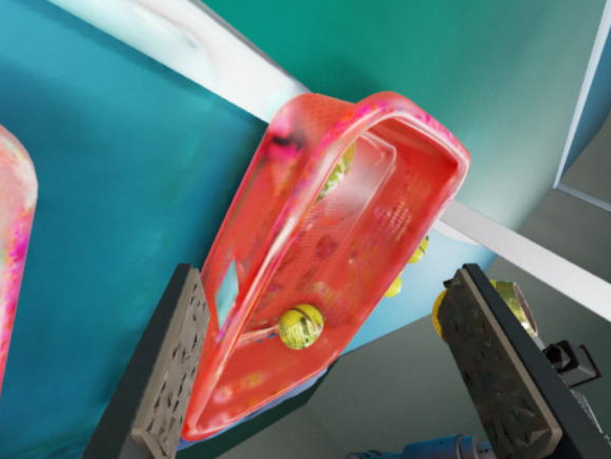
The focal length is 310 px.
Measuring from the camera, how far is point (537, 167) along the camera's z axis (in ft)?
3.999

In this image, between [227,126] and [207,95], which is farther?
[227,126]

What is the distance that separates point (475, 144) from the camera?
595 millimetres

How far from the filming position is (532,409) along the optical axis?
0.069 meters

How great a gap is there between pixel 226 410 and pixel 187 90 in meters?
0.307

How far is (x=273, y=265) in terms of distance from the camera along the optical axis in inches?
7.70

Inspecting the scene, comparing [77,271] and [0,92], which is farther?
[77,271]

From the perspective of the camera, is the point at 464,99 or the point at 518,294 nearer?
the point at 518,294

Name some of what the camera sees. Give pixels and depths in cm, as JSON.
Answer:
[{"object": "yellow dotted container", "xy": [301, 328], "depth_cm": 40.9}]

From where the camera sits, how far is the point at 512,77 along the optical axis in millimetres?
527

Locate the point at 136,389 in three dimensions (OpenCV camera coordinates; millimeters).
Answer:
(-36, 34, 66)

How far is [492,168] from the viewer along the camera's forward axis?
0.777 metres

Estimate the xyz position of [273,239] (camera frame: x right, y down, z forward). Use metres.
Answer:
(-0.020, 0.006, 0.190)

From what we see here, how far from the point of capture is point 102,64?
15.1 centimetres

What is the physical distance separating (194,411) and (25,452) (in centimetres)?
15.7

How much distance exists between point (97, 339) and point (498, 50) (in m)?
0.579

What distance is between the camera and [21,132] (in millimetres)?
145

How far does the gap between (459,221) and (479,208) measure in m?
0.515
